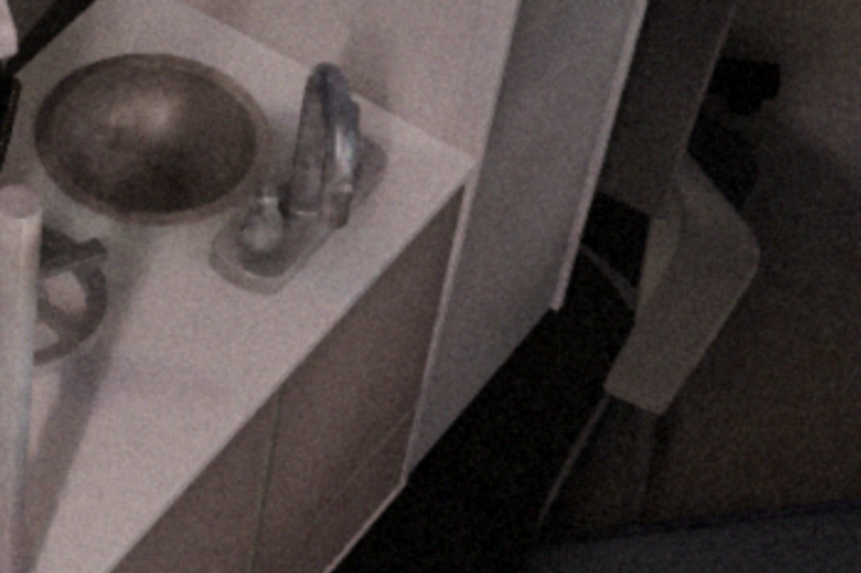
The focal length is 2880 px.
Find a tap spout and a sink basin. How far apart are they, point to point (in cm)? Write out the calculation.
Tap spout: pixel (323, 141), depth ≈ 189.5 cm
Sink basin: pixel (151, 106), depth ≈ 205.8 cm
Offset across the image ≈ 12.2 cm
Depth offset = 205.8 − 189.5 = 16.3 cm
Distance = √(offset across the image² + depth offset²) = √(12.2² + 16.3²) = 20.4 cm
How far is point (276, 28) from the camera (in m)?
2.037
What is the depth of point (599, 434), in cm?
289.4
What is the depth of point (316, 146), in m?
1.895
